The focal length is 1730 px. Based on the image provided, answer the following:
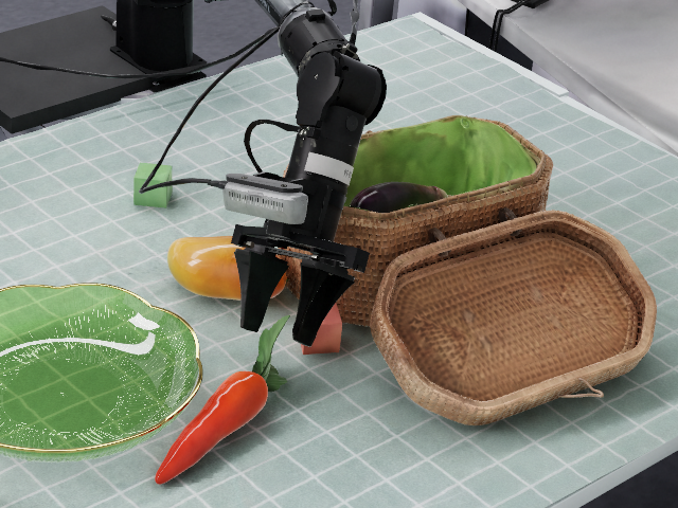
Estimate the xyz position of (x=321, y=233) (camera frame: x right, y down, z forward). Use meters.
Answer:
(-0.015, -0.018, 1.533)

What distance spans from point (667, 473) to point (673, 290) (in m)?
1.007

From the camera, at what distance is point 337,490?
4.768ft

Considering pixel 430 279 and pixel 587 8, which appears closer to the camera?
pixel 430 279

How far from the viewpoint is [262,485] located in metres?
1.452

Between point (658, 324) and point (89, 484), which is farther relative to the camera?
point (658, 324)

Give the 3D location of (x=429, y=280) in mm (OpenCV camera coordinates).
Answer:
(84, 25, 1603)

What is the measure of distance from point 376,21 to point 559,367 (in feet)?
4.008

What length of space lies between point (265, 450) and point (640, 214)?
587mm

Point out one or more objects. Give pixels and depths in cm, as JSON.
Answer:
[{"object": "green plate", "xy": [84, 344], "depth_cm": 159.1}, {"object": "red carrot", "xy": [239, 410], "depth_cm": 149.1}]

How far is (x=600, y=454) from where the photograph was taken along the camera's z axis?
59.87 inches

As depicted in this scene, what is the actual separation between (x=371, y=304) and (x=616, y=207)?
381 mm

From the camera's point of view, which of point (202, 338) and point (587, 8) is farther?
point (587, 8)

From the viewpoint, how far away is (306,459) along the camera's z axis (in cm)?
148.4

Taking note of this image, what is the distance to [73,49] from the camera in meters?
2.088

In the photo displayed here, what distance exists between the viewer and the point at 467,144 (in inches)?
70.14

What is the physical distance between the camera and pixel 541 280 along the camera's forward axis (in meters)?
1.634

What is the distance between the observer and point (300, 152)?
1.544 metres
